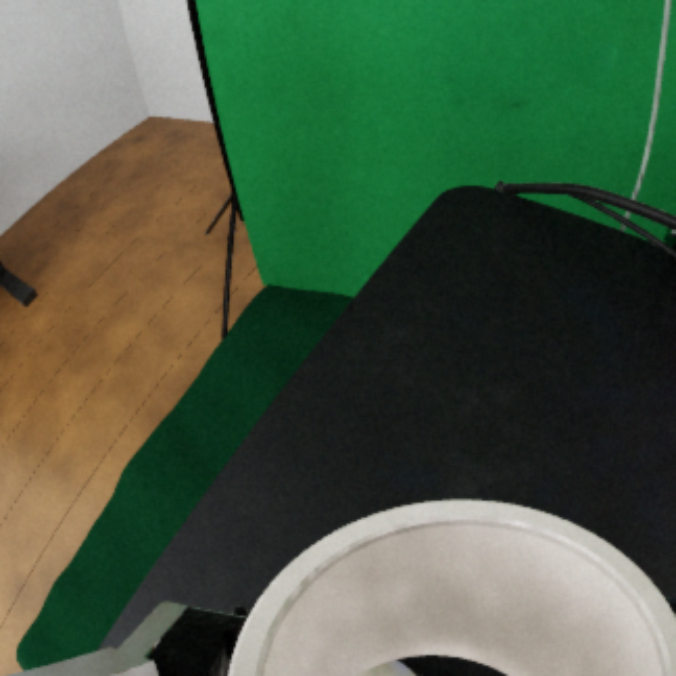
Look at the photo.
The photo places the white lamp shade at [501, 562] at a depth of 70 mm.
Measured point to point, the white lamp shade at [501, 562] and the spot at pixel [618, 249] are 373 mm apart.
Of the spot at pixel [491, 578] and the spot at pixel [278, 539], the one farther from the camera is the spot at pixel [278, 539].
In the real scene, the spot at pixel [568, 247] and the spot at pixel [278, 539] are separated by 322 mm, point to point.
